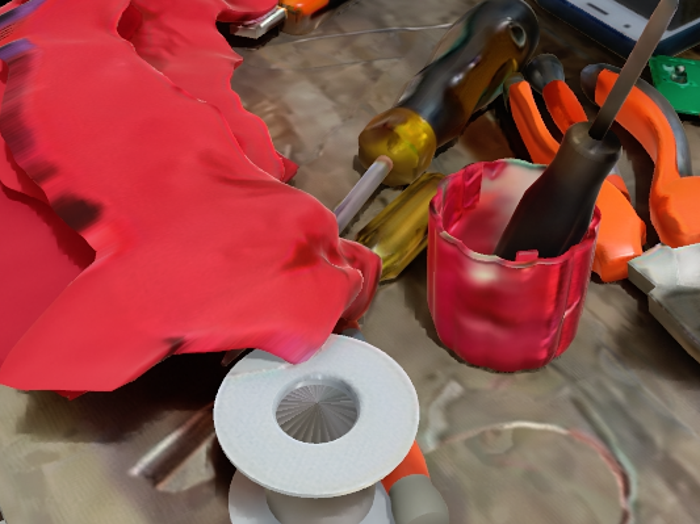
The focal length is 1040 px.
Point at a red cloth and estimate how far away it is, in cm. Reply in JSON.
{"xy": [97, 193], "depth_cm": 31.4}
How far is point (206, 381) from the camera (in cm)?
33.4
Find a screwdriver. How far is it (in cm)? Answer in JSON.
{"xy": [549, 86], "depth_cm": 42.6}
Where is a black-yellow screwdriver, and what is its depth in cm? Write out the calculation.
Position in the image: (486, 61)
Edges: (401, 88), (453, 138)
Apparent size = √((453 − 401)² + (138 − 88)²) = 72 px
Real size ≈ 2.8 cm
Depth = focal length × real size / apparent size = 1040 × 2.8 / 72 = 40.4 cm
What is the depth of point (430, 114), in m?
0.396
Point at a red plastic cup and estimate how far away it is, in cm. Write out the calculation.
Position in the image: (514, 304)
Edges: (428, 250), (589, 279)
Apparent size = √((589 − 428)² + (279 − 250)²) = 164 px
Real size ≈ 4.9 cm
Depth = focal length × real size / apparent size = 1040 × 4.9 / 164 = 31.1 cm
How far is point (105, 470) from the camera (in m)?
0.310
